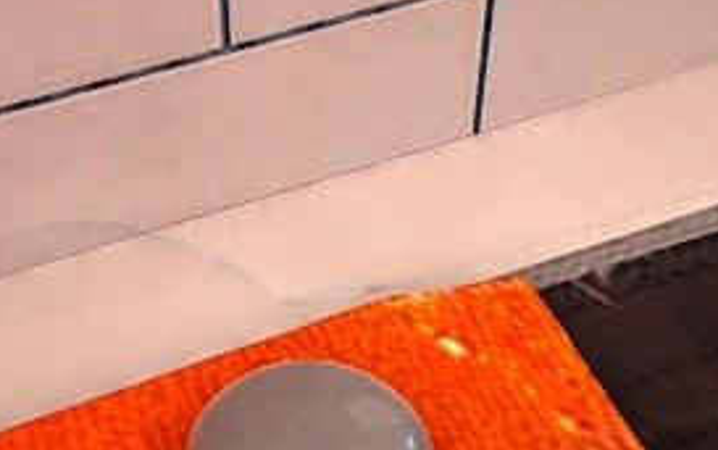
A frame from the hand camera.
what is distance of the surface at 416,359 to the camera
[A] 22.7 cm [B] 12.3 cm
[A] 22.7 cm
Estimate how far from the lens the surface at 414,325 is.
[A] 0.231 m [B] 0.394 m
[A] 0.231 m
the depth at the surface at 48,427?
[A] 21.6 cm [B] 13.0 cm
[A] 21.6 cm
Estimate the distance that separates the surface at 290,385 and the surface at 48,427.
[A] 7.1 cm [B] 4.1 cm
[B] 4.1 cm
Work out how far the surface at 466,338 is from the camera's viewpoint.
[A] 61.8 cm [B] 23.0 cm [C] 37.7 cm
[B] 23.0 cm
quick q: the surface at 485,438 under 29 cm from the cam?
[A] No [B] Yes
[B] Yes
